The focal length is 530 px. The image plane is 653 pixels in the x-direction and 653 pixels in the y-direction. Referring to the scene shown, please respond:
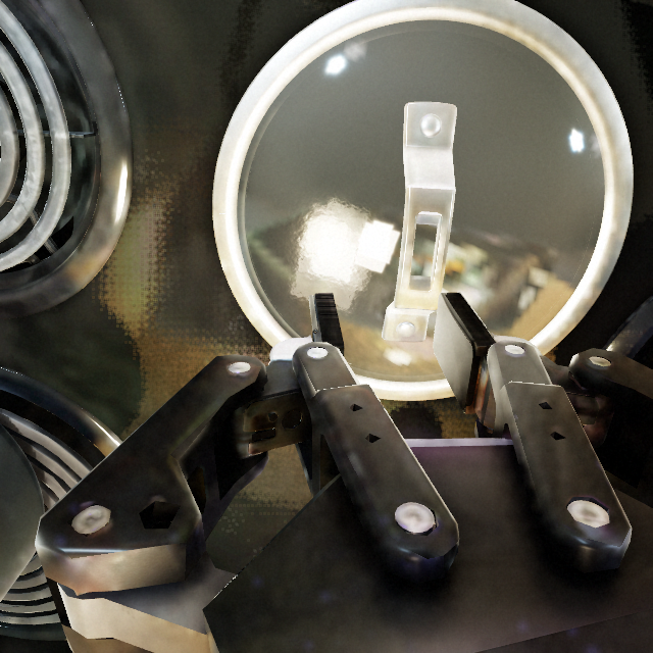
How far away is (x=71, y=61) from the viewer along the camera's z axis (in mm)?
225

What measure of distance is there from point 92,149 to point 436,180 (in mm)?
175

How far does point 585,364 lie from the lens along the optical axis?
122 mm

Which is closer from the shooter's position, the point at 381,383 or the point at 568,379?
the point at 568,379

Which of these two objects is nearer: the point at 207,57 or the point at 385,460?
the point at 385,460

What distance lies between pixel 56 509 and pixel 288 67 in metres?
0.182

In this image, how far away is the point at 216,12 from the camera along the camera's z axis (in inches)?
8.23

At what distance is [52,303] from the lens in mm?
268

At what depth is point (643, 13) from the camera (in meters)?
0.197

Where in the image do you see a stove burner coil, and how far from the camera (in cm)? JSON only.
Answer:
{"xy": [22, 214], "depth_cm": 23.8}

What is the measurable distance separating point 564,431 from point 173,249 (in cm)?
20.4

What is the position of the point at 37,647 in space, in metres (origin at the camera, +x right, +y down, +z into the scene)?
(-0.216, 0.239, 0.394)

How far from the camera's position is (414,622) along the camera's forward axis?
68 millimetres

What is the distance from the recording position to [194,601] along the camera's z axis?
0.252ft

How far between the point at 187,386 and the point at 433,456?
0.052 m

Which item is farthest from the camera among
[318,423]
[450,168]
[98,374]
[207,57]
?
[98,374]

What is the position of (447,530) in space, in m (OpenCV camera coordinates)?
(0.017, 0.028, 0.073)

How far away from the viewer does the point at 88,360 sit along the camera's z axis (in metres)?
0.283
